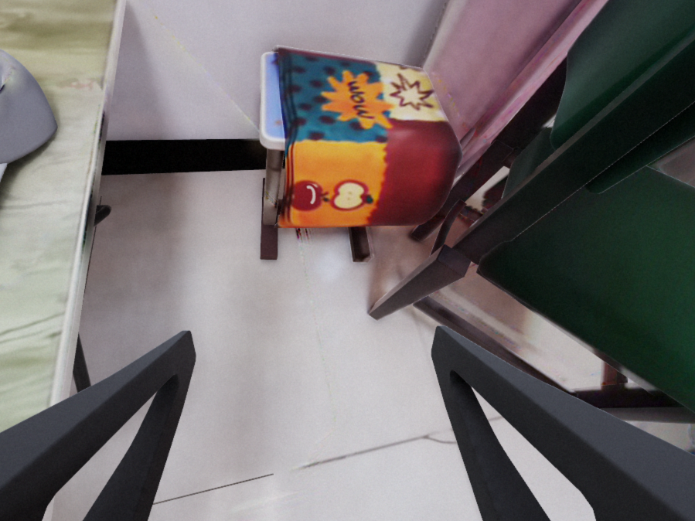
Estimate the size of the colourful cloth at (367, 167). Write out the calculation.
True size ≈ 34.4 cm
Edge pixels: (366, 58), (368, 226)
Apparent size = √((368 - 366)² + (226 - 58)²) = 168 px
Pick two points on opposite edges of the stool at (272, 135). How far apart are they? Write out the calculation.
True size ≈ 47.9 cm
Edge pixels: (272, 51), (272, 259)
Apparent size = 259 - 51 = 208 px
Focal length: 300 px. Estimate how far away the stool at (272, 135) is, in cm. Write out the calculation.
Depth = focal length × true size / apparent size = 300 × 47.9 / 208 = 69.1 cm
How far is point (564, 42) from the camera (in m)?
0.537
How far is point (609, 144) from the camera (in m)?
0.277
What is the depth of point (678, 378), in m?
0.385
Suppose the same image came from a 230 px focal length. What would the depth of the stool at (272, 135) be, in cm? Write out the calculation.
Depth = focal length × true size / apparent size = 230 × 47.9 / 208 = 53.0 cm
